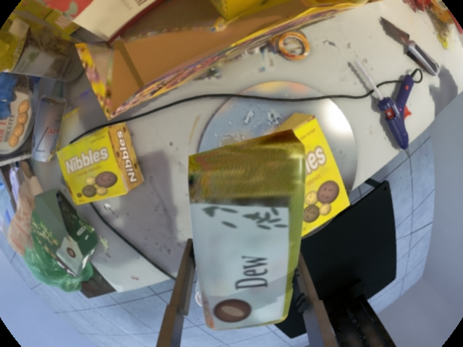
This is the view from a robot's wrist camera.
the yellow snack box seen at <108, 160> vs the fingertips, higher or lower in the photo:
higher
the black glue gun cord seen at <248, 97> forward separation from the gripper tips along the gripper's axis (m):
0.16
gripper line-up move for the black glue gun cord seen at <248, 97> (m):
right by 0.01, up by 0.09
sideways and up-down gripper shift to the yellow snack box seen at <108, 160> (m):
left by 0.17, up by 0.03
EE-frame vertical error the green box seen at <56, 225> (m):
down by 0.08
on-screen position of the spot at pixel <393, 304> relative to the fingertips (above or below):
below
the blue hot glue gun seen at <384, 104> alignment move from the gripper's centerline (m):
right by 0.24, up by 0.11
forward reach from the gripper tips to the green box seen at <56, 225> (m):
0.07
